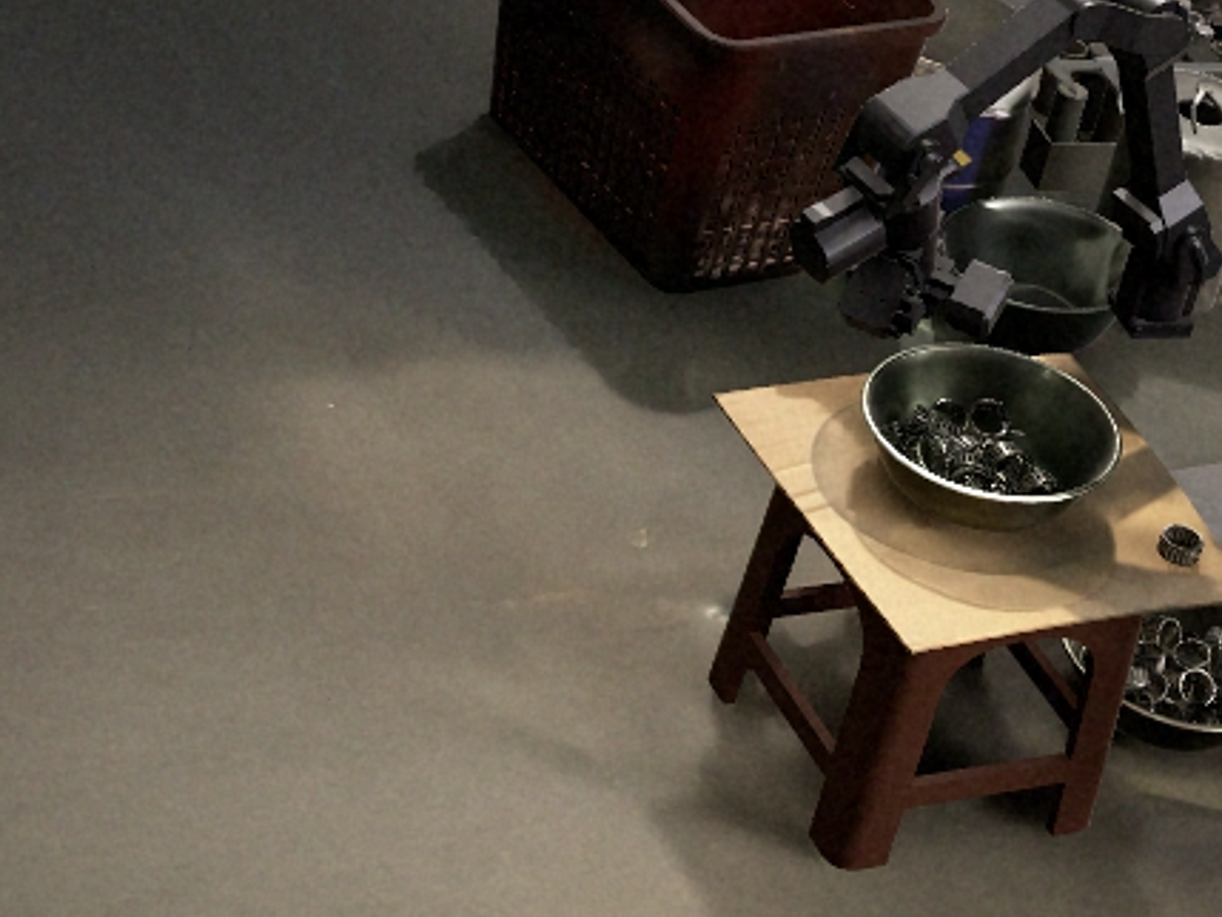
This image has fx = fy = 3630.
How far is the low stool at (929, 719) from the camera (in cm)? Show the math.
Actual size ~ 33.9 cm
Edges: (718, 645), (1102, 781)
Size in pixels = sqrt((1102 - 718)**2 + (781 - 645)**2) = 407 px
Distance from the camera = focal length * actual size / size in pixels = 3630 * 33.9 / 407 = 302.4 cm
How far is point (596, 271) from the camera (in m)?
3.559
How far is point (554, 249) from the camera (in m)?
3.575
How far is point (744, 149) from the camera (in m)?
3.479
